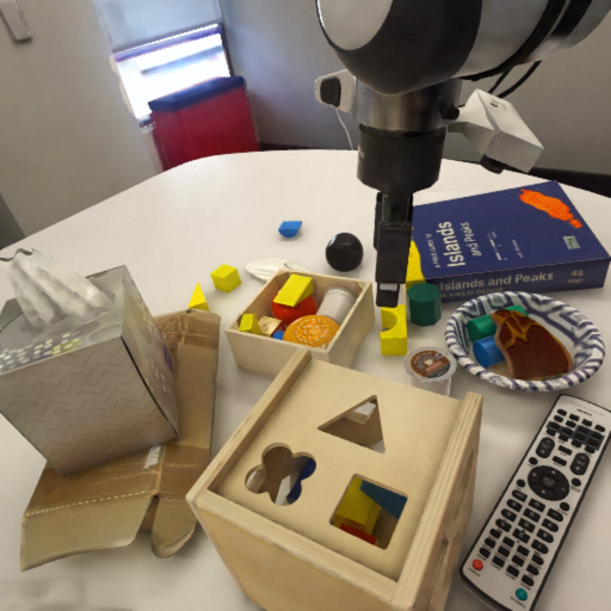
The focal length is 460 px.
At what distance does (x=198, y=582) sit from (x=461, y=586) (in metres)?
0.203

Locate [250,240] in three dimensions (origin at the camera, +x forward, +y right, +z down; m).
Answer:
(0.824, -0.099, -0.116)

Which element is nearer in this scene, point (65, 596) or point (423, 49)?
point (423, 49)

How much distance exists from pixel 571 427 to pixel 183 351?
0.394 meters

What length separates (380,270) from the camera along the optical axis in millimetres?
408

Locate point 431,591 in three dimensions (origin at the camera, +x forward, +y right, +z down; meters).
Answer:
(0.262, 0.071, 0.162)

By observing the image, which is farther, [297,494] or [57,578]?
[57,578]

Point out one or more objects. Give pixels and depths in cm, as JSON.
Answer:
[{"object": "grey patterned tissue box", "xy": [71, 351], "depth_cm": 34.4}, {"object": "wooden shape sorter box", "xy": [440, 500], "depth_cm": 24.7}, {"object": "yellow block", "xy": [394, 337], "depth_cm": 51.9}, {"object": "brown cardboard box", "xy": [192, 340], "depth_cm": 54.4}]

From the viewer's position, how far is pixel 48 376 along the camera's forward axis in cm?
35.0

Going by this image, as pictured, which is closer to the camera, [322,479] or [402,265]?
[322,479]

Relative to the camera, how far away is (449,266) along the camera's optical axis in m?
0.587

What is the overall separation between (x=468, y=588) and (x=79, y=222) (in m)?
1.006

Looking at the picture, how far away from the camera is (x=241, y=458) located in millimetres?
303

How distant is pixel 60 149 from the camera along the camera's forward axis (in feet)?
6.570

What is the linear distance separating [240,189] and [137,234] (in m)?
0.245

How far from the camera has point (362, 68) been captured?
24.3cm

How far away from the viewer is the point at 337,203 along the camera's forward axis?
0.886m

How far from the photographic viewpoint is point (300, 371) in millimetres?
353
